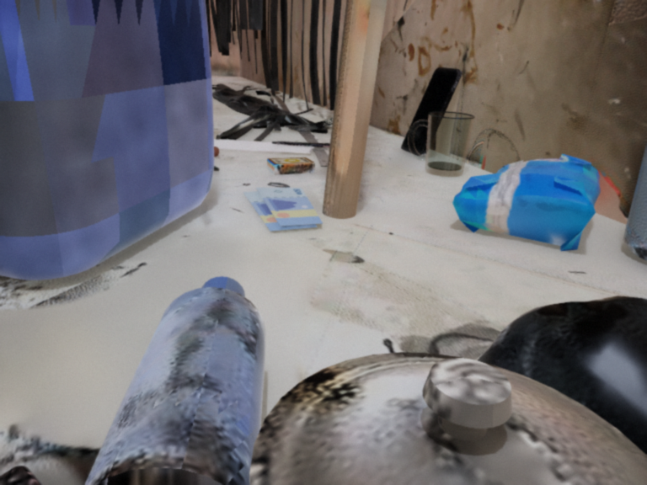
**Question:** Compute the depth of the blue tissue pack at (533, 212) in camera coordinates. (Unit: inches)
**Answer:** 18.8 inches.

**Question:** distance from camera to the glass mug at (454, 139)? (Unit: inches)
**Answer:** 27.8 inches.

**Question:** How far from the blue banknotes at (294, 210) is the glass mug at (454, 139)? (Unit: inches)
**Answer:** 11.6 inches.

